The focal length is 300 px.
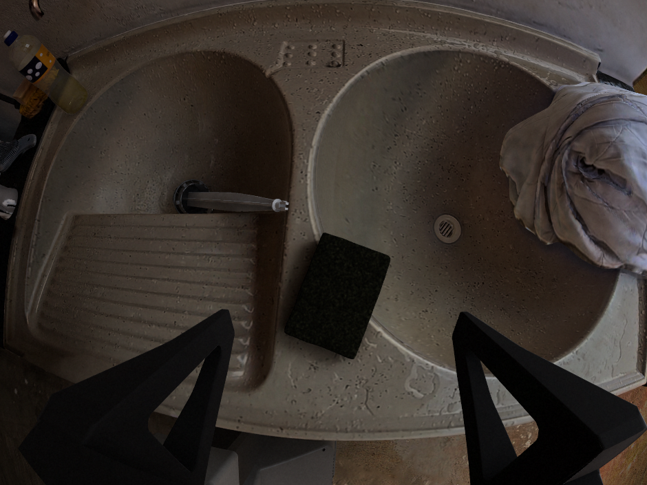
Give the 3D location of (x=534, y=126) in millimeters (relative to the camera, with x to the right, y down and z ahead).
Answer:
(304, -169, 344)

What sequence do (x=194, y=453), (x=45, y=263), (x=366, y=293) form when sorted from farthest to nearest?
(x=45, y=263), (x=366, y=293), (x=194, y=453)

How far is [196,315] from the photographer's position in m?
0.348

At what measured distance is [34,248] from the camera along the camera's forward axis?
36.2 centimetres

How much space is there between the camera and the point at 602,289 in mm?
312

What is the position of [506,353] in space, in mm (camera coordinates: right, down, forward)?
(51, 31, 69)

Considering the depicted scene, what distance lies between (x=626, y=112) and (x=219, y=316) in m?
0.457

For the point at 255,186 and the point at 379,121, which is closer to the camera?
the point at 379,121

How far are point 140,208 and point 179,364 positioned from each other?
2.000ft

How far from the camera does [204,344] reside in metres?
0.091

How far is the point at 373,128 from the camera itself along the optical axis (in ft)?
1.571

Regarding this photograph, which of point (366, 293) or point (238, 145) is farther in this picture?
point (238, 145)

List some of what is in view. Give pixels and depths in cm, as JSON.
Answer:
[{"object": "long light-grey rod", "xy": [196, 190], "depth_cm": 58.0}, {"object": "clear bottle", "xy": [47, 79], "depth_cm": 30.5}, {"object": "grey brush", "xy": [1, 162], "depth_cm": 35.1}]

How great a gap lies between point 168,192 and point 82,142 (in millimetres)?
222

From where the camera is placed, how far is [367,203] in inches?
20.07

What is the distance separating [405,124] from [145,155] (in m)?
0.529

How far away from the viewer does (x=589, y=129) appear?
0.251m

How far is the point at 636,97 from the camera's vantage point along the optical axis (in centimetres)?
20.6
